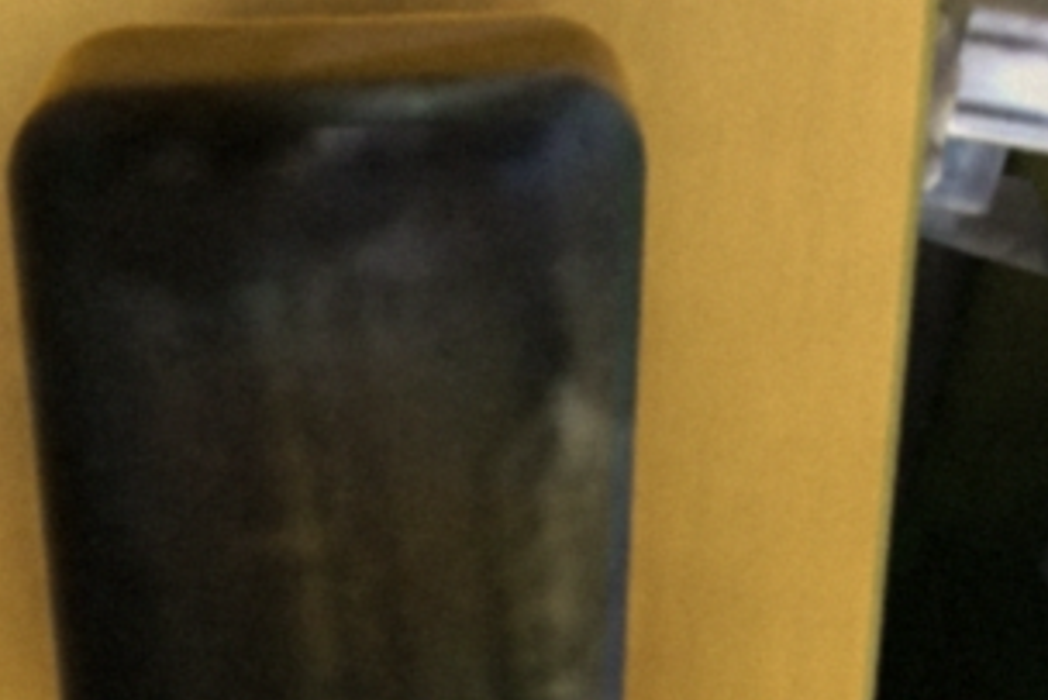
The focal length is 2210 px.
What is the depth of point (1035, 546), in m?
1.008
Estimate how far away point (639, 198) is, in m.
0.150
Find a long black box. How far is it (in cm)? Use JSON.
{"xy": [274, 250], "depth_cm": 14.7}
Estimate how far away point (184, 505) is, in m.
0.156
